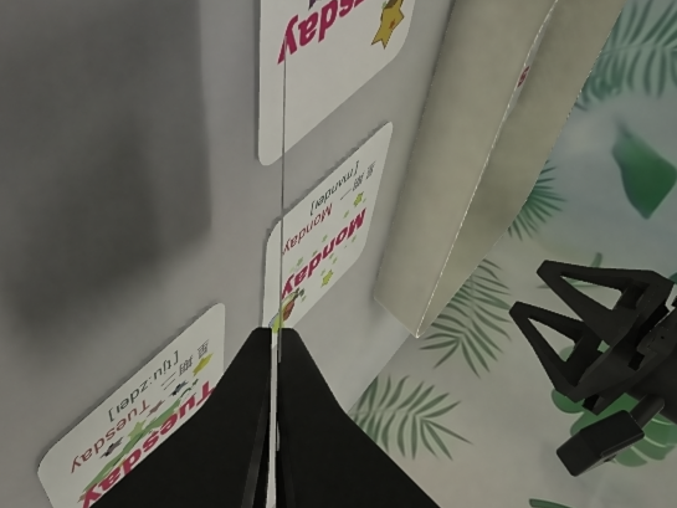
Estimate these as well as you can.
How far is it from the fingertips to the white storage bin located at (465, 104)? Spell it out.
Two hundred fifty-five millimetres.
